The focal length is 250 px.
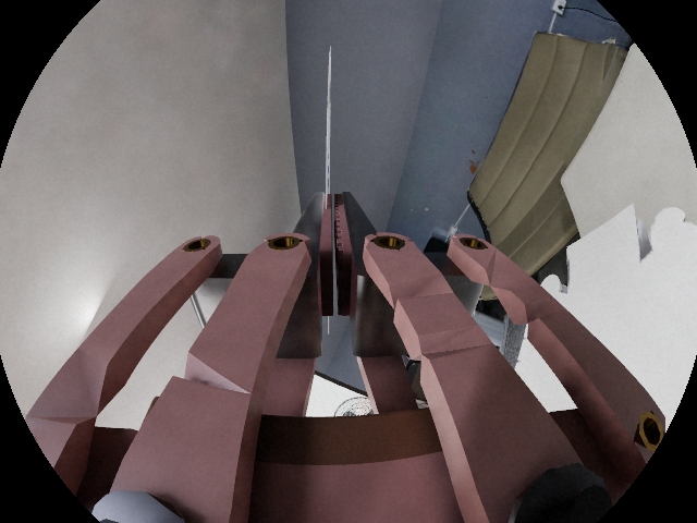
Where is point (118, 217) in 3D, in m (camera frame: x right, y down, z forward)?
(-1.323, -0.253, 0.976)

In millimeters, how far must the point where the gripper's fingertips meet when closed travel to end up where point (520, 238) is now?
1819

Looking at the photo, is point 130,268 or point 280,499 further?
point 130,268

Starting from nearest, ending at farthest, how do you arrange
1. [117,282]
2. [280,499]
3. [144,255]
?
[280,499] → [117,282] → [144,255]

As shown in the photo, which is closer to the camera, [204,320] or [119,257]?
[204,320]

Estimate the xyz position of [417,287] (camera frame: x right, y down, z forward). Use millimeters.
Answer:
(10, 4, 35)

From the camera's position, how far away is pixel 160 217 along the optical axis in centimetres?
130.6

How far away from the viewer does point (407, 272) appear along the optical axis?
1.43 inches

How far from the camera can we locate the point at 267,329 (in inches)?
0.99

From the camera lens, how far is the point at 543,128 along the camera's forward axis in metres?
1.09

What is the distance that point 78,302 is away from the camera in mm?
803

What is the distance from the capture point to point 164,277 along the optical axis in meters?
0.03

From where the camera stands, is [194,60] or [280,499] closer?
[280,499]

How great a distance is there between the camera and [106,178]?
31.87 inches

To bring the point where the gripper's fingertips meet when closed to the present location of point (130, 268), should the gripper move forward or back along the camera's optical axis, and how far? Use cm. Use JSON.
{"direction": "forward", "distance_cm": 106.0}

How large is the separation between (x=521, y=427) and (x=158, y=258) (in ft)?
6.36

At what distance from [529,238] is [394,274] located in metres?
1.74

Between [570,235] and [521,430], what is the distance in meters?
1.41

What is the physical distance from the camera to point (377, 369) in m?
0.05

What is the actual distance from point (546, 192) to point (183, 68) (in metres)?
2.35

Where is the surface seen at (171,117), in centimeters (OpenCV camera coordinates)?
(-106.4, -86.8, 104.8)

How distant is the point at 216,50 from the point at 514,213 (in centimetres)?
240.8

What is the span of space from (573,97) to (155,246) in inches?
111.22

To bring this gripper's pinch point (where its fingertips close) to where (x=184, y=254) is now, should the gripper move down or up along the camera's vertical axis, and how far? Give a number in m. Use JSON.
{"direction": "down", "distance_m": 0.019}

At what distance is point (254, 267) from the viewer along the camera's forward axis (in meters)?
0.04

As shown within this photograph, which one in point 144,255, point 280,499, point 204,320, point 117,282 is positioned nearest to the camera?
point 280,499

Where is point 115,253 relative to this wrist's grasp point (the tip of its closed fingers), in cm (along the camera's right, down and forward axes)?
(-138.8, -2.9, 92.1)
